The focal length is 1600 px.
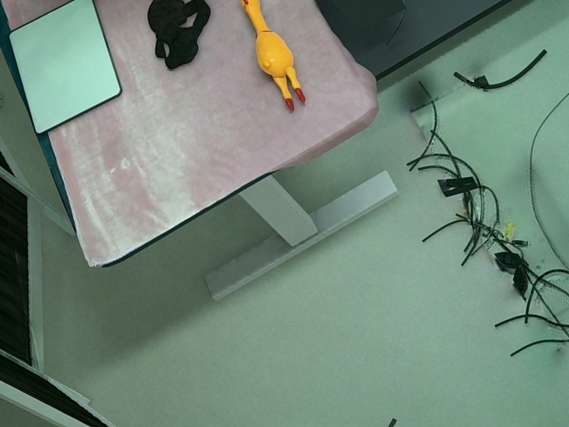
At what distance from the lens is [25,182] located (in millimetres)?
4252

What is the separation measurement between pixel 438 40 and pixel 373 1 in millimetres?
309

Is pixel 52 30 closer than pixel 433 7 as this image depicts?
Yes

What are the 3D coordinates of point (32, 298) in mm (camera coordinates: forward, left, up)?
(4080, 643, -216)

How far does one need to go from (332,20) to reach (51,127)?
0.892 metres

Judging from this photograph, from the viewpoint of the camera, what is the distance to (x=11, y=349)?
393.5 cm

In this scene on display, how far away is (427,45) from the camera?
4086mm

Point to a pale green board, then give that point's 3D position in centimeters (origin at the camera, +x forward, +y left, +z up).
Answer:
(75, 83), at (372.5, 48.7, 30.3)

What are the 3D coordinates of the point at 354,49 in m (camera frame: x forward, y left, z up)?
(4.155, -0.181, 0.425)

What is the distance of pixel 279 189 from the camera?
3899 mm

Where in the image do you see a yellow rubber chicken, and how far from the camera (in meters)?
(280, 63), 3.478 meters

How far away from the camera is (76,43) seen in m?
3.764

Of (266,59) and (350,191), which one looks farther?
(350,191)

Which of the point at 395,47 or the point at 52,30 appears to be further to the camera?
the point at 395,47

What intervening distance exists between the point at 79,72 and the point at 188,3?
0.997 ft

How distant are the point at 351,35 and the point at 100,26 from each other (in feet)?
2.416

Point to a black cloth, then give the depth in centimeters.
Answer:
(165, 13), 369.8 centimeters

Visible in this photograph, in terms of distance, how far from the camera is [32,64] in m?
3.788

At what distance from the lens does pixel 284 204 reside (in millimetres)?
3942

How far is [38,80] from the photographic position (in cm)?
376.6
